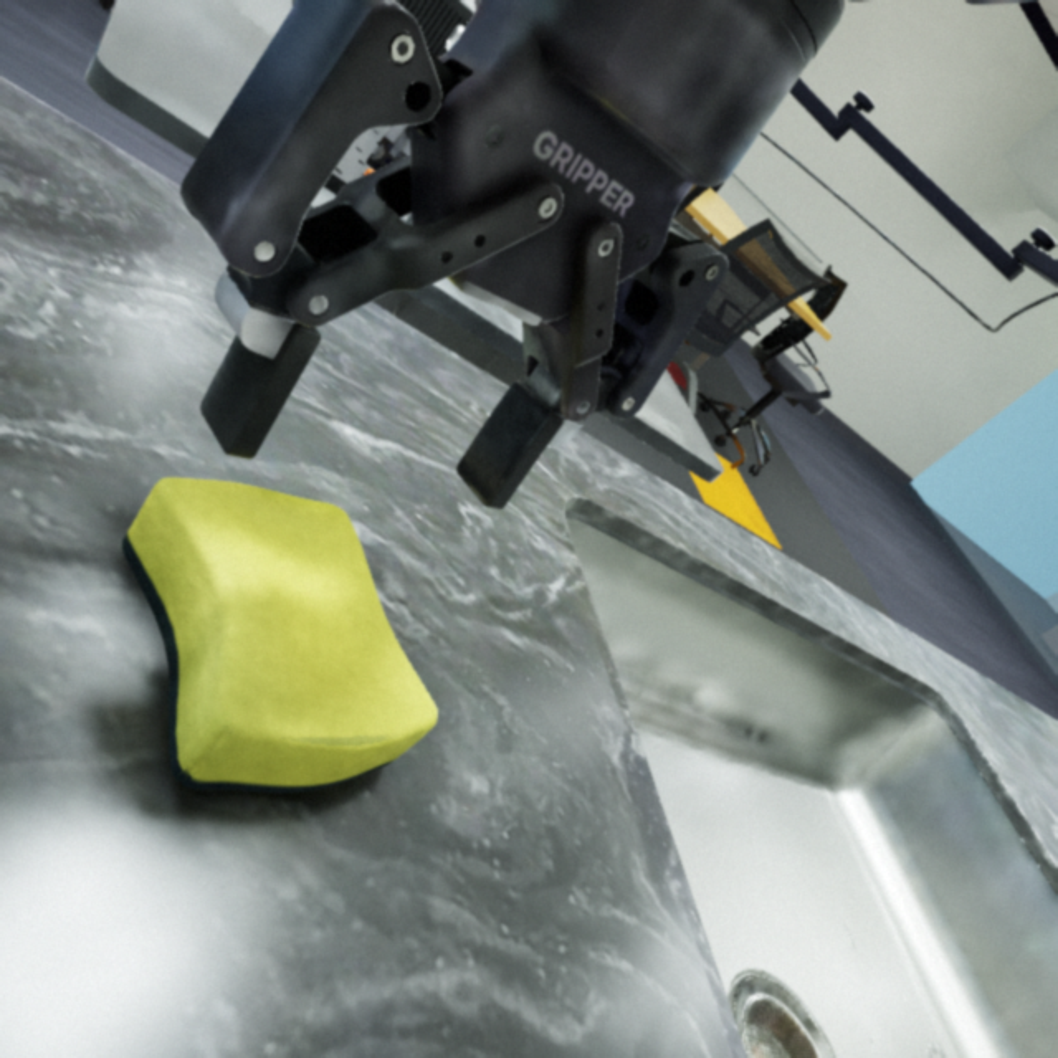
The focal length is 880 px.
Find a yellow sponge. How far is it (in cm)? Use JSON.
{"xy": [271, 586], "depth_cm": 25.5}
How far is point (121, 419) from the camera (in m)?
0.31
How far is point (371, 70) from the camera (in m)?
0.17
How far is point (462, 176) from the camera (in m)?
0.20
